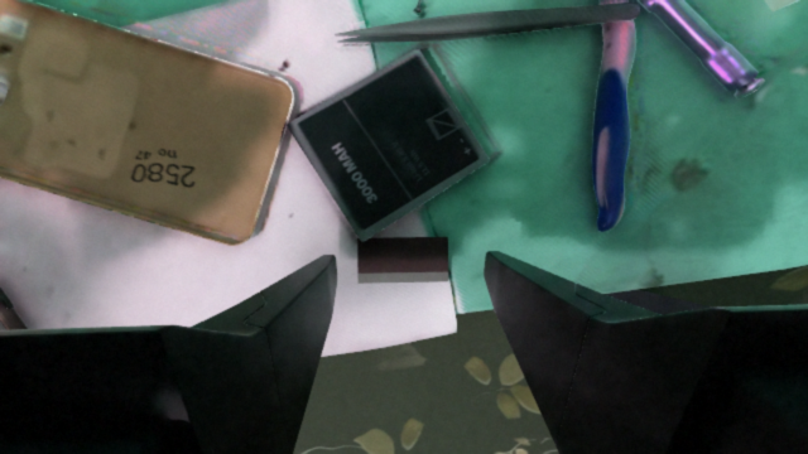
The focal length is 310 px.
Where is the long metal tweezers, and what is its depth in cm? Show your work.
Pixel: (388, 33)
Edges: (348, 37), (639, 8)
Apparent span = sqrt((639 - 348)^2 + (37 - 8)^2) = 292 px
Physical span ≈ 13.4 cm
Distance = focal length * physical span / apparent span = 310 * 13.4 / 292 = 14.2 cm
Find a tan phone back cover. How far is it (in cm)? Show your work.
Pixel: (58, 109)
Edges: (99, 206), (151, 37)
Apparent span = sqrt((151 - 99)^2 + (206 - 37)^2) = 177 px
Physical span ≈ 8.2 cm
Distance = focal length * physical span / apparent span = 310 * 8.2 / 177 = 14.4 cm
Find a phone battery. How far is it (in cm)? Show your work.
Pixel: (399, 148)
Edges: (323, 184), (453, 101)
Apparent span = sqrt((453 - 323)^2 + (184 - 101)^2) = 154 px
Physical span ≈ 7.2 cm
Distance = focal length * physical span / apparent span = 310 * 7.2 / 154 = 14.5 cm
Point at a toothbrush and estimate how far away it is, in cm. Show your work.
Pixel: (616, 124)
Edges: (605, 231), (618, 21)
Apparent span = sqrt((618 - 605)^2 + (231 - 21)^2) = 210 px
Physical span ≈ 9.8 cm
Distance = focal length * physical span / apparent span = 310 * 9.8 / 210 = 14.5 cm
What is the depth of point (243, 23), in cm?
14.9
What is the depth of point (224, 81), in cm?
14.7
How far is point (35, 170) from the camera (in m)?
0.144
